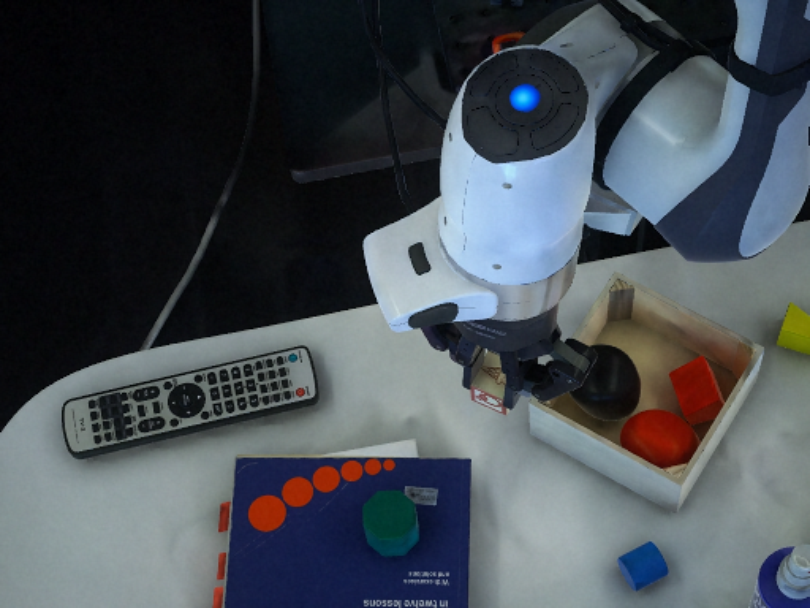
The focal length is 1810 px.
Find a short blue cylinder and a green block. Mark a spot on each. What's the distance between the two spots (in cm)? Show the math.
Short blue cylinder: pixel (635, 570), depth ≈ 134.8 cm
Green block: pixel (388, 516), depth ≈ 132.1 cm
Difference across the image ≈ 18.8 cm
Depth difference = 134.8 - 132.1 = 2.7 cm
Straight-line distance = √(difference across the image² + depth difference²) = √(18.8² + 2.7²) = 19.0 cm
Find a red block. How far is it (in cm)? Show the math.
Position in the image: (700, 380)
Edge pixels: (686, 363), (708, 420)
Size in the image = √((708 - 686)² + (420 - 363)²) = 61 px
Real size ≈ 4.9 cm
Distance = focal length · real size / size in the image = 1810 · 4.9 / 61 = 145.4 cm
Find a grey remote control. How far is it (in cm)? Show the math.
Position in the image: (227, 398)
Edge pixels: (63, 432), (316, 373)
Size in the image = √((316 - 63)² + (432 - 373)²) = 260 px
Real size ≈ 20.6 cm
Distance = focal length · real size / size in the image = 1810 · 20.6 / 260 = 143.4 cm
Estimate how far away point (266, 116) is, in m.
2.468
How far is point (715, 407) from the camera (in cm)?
140.1
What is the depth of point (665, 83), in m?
1.024
